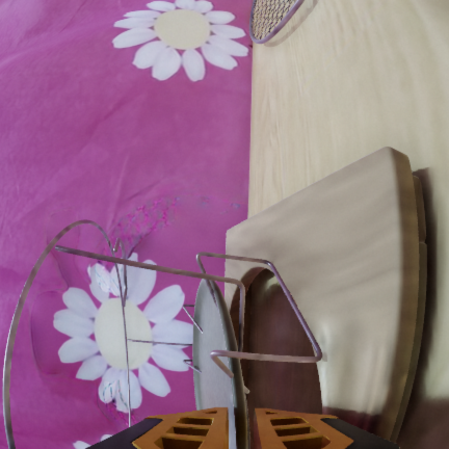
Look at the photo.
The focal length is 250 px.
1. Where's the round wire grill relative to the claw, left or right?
My answer: right.
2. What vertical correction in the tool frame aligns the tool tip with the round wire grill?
Should be 271 millimetres up.
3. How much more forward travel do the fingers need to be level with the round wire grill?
14 millimetres along the approach axis.
